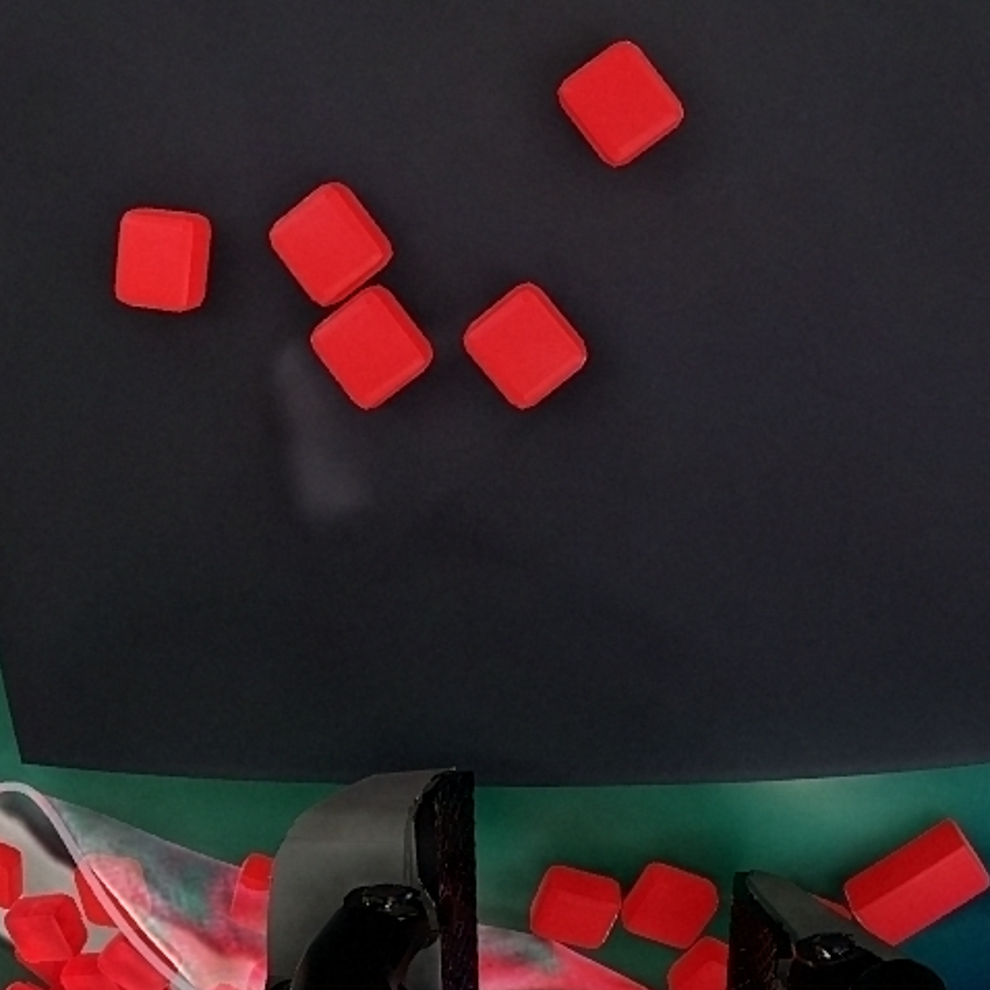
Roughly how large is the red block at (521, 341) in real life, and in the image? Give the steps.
Physical size ≈ 1.2 cm
Edges: (492, 306), (557, 384)
Apparent size = √((557 − 492)² + (384 − 306)²) = 102 px
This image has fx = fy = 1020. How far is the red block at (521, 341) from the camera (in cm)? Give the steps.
Depth = focal length × physical size / apparent size = 1020 × 1.2 / 102 = 12.0 cm
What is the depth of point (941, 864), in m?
0.140
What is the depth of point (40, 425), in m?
0.131
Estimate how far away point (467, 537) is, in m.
0.134
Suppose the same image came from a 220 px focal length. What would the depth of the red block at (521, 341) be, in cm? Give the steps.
Depth = focal length × physical size / apparent size = 220 × 1.2 / 102 = 2.6 cm
